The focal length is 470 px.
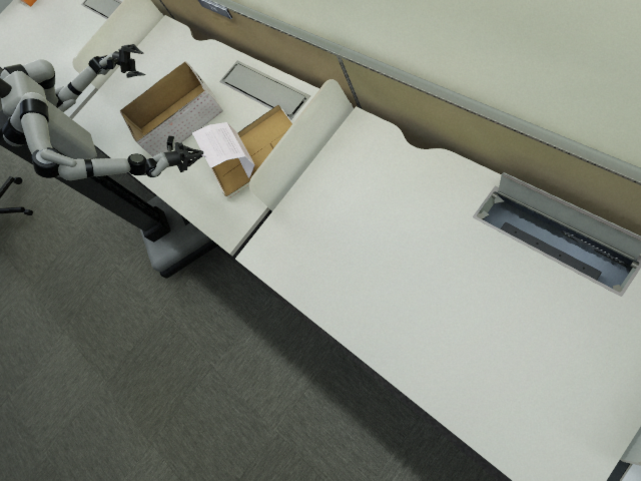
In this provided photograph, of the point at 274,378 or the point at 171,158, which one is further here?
the point at 274,378

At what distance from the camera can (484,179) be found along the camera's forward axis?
1.652 metres

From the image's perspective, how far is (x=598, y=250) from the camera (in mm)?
1540

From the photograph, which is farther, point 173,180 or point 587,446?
point 173,180

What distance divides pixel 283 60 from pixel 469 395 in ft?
5.224

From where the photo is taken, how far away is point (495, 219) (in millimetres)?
1712

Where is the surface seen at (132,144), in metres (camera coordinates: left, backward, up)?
(0.914, -2.322, 0.466)

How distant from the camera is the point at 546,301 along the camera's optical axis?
1438 millimetres

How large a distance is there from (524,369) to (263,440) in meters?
1.407

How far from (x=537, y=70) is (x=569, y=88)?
3.60 inches

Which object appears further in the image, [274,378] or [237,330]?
[237,330]

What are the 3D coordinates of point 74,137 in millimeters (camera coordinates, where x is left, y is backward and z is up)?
(1036, -2015, 433)

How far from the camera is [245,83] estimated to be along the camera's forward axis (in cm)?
222.3

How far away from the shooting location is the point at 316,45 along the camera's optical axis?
70.86 inches

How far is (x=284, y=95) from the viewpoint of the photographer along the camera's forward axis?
2.113 m

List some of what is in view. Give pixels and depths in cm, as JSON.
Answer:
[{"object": "grey metal grommet cover", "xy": [270, 89], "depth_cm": 215.5}, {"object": "cardboard box", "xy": [182, 99], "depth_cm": 232.1}, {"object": "white paper", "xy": [221, 143], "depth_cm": 189.2}]

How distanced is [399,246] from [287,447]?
121.7 centimetres

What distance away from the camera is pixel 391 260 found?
5.429ft
